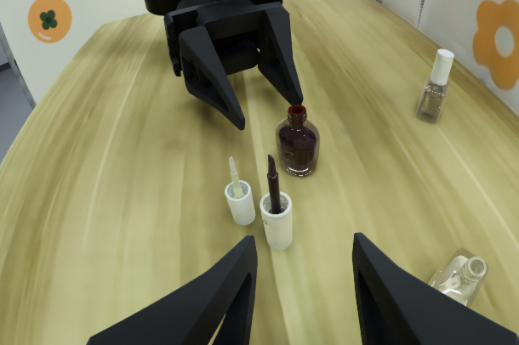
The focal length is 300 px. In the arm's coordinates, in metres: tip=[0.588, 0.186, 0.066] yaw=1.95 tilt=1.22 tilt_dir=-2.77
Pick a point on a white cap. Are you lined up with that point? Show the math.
White cap: at (280, 220)
Where the gripper would land, going straight down: (302, 292)
Gap right in the picture ≈ -0.011 m
Gap up in the picture ≈ 0.028 m
Picture right, in the arm's axes = (cos(yaw), sin(yaw)) = (cos(1.95), sin(1.95)) = (-0.370, 0.929)
Picture up, in the arm's axes = (-sin(yaw), cos(yaw)) = (-0.929, -0.370)
Move = gap right * picture right + gap up * picture up = -0.011 * (-0.370, 0.929) + 0.028 * (-0.929, -0.370) = (-0.022, -0.021) m
Goal = tip + move = (0.588, 0.186) + (-0.022, -0.021) = (0.566, 0.165) m
Length of the move = sqrt((-0.022)^2 + (-0.021)^2) = 0.030 m
Lined up (within 0.02 m)? 0.030 >= 0.02, so no
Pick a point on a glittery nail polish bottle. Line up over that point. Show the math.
Glittery nail polish bottle: at (433, 93)
Where the gripper would land, going straight down: (302, 292)
Gap right in the picture ≈ 0.118 m
Gap up in the picture ≈ 0.154 m
Picture right, in the arm's axes = (cos(yaw), sin(yaw)) = (cos(1.95), sin(1.95)) = (-0.370, 0.929)
Picture up, in the arm's axes = (-sin(yaw), cos(yaw)) = (-0.929, -0.370)
Move = gap right * picture right + gap up * picture up = 0.118 * (-0.370, 0.929) + 0.154 * (-0.929, -0.370) = (-0.187, 0.053) m
Goal = tip + move = (0.588, 0.186) + (-0.187, 0.053) = (0.401, 0.239) m
Length of the move = sqrt((-0.187)^2 + 0.053^2) = 0.194 m
Lined up before moving (within 0.02 m)? 0.194 >= 0.02, so no
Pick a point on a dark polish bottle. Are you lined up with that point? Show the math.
Dark polish bottle: at (303, 147)
Where the gripper would land, going straight down: (302, 292)
Gap right in the picture ≈ 0.001 m
Gap up in the picture ≈ 0.087 m
Picture right, in the arm's axes = (cos(yaw), sin(yaw)) = (cos(1.95), sin(1.95)) = (-0.370, 0.929)
Picture up, in the arm's axes = (-sin(yaw), cos(yaw)) = (-0.929, -0.370)
Move = gap right * picture right + gap up * picture up = 0.001 * (-0.370, 0.929) + 0.087 * (-0.929, -0.370) = (-0.081, -0.031) m
Goal = tip + move = (0.588, 0.186) + (-0.081, -0.031) = (0.507, 0.155) m
Length of the move = sqrt((-0.081)^2 + (-0.031)^2) = 0.087 m
Lined up (within 0.02 m)? 0.087 >= 0.02, so no
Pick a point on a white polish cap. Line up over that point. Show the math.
White polish cap: at (441, 63)
Where the gripper would land, going straight down: (302, 292)
Gap right in the picture ≈ 0.122 m
Gap up in the picture ≈ 0.162 m
Picture right, in the arm's axes = (cos(yaw), sin(yaw)) = (cos(1.95), sin(1.95)) = (-0.370, 0.929)
Picture up, in the arm's axes = (-sin(yaw), cos(yaw)) = (-0.929, -0.370)
Move = gap right * picture right + gap up * picture up = 0.122 * (-0.370, 0.929) + 0.162 * (-0.929, -0.370) = (-0.196, 0.053) m
Goal = tip + move = (0.588, 0.186) + (-0.196, 0.053) = (0.392, 0.239) m
Length of the move = sqrt((-0.196)^2 + 0.053^2) = 0.203 m
Lined up before moving (within 0.02 m)? 0.203 >= 0.02, so no
